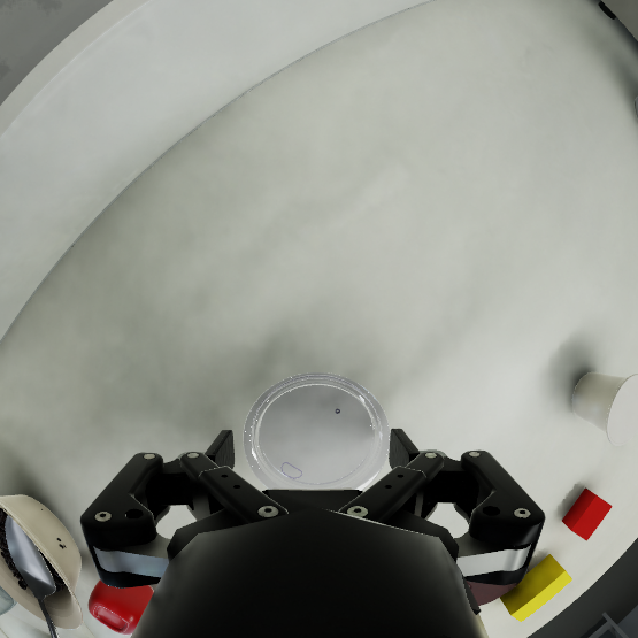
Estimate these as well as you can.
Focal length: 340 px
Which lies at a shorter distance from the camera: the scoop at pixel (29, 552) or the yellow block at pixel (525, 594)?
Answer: the scoop
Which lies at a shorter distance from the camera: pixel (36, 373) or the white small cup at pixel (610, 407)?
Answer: the white small cup at pixel (610, 407)
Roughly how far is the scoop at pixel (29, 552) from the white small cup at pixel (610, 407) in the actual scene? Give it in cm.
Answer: roughly 44.2cm
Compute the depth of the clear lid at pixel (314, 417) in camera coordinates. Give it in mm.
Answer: roughly 183mm
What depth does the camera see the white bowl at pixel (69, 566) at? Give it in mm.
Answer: roughly 162mm
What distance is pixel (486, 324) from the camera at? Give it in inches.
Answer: roughly 7.5in
